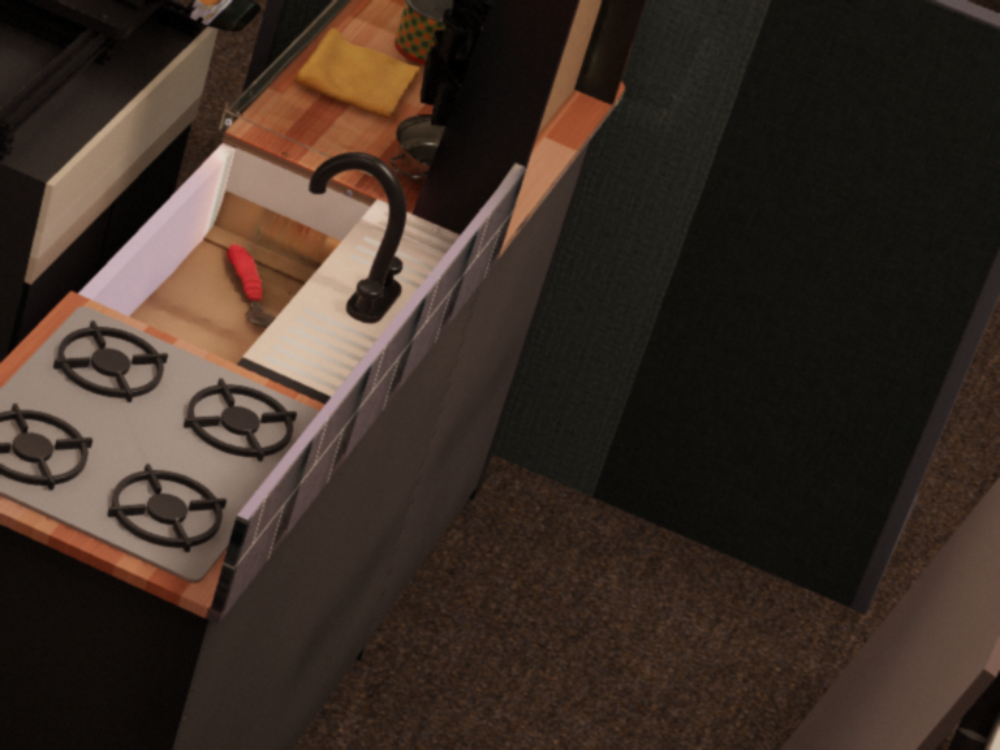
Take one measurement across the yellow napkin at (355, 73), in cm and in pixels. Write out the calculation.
Real size: about 9.8 cm
Edges: (312, 54), (402, 95)
Size in pixels = sqrt((402 - 312)^2 + (95 - 54)^2) = 99 px
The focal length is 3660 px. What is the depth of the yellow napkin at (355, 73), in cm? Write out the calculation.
Distance = focal length * real size / size in pixels = 3660 * 9.8 / 99 = 362.3 cm
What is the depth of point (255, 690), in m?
3.275
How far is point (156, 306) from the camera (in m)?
3.415
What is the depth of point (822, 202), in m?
3.840
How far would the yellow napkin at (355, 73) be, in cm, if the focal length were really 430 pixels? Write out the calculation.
Distance = focal length * real size / size in pixels = 430 * 9.8 / 99 = 42.6 cm
